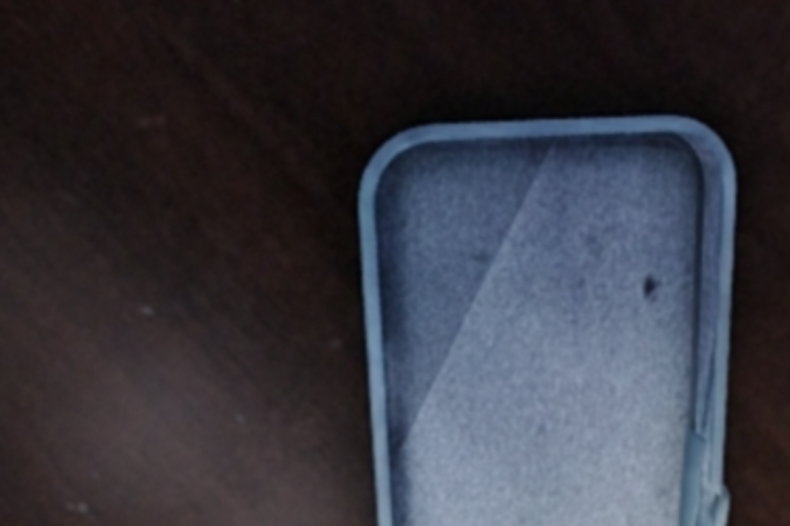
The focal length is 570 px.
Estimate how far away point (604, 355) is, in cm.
12.7
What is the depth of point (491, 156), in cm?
11.7
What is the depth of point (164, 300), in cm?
12.2
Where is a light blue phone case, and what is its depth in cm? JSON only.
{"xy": [512, 336], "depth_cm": 12.4}
